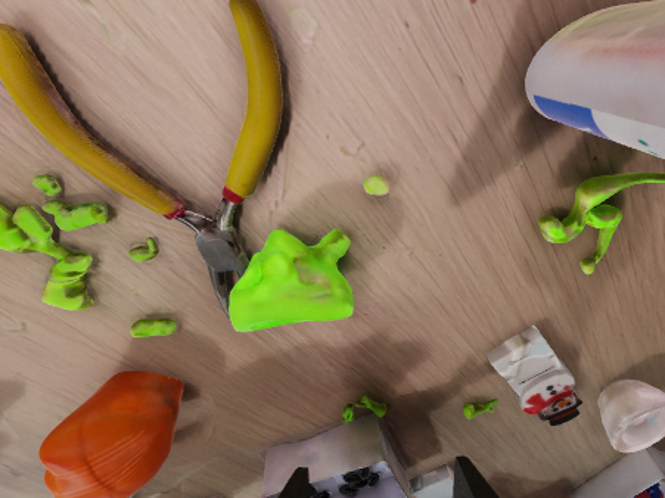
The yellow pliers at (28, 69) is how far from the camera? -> 10.0 cm
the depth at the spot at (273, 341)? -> 17.5 cm
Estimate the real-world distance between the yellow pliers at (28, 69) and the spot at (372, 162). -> 10.7 cm
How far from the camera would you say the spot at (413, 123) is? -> 11.2 cm
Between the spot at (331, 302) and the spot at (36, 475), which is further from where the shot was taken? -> the spot at (36, 475)
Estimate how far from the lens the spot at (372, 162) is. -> 12.1 cm
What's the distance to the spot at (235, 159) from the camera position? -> 11.1 cm
